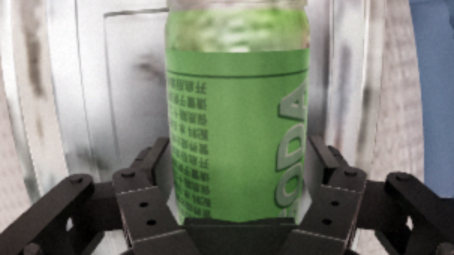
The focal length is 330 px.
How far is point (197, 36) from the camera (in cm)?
9.9
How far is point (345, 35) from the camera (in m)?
0.14
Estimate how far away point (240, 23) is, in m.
0.10
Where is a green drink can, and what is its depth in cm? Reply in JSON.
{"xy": [219, 65], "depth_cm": 9.9}
